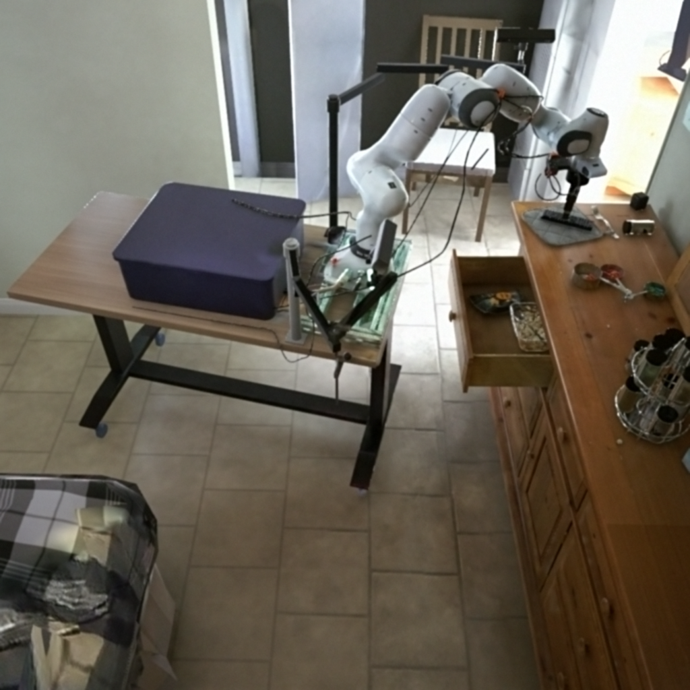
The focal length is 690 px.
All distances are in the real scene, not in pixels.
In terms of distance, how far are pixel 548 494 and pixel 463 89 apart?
3.909 ft

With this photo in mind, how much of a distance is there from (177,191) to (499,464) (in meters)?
1.558

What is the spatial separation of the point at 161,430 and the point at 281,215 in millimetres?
1088

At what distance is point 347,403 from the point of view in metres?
2.693

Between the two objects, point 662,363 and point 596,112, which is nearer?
point 662,363

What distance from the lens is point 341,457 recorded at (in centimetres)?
268.5

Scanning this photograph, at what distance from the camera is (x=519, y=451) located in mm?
2408

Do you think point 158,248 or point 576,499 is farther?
point 158,248

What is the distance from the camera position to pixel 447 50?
3.614 m

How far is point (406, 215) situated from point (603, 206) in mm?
1408

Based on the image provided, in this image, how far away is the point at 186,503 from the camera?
99.54 inches

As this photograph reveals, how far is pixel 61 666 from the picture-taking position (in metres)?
1.552

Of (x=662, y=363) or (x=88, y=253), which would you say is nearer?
(x=662, y=363)

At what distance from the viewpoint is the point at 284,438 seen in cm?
274.7

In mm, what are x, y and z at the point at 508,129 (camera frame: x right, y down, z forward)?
(928, -1226, 3914)

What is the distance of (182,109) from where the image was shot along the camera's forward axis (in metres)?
2.538

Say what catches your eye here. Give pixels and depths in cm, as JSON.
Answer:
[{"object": "black bag", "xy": [492, 304], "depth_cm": 233.3}, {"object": "chrome spice rack", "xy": [633, 419], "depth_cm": 170.2}, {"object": "wooden furniture", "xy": [513, 414], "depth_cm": 250.0}, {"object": "cloth pot holder", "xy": [568, 235], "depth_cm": 224.9}]

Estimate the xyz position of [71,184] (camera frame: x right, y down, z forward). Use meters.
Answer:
(-1.097, -0.643, 2.769)
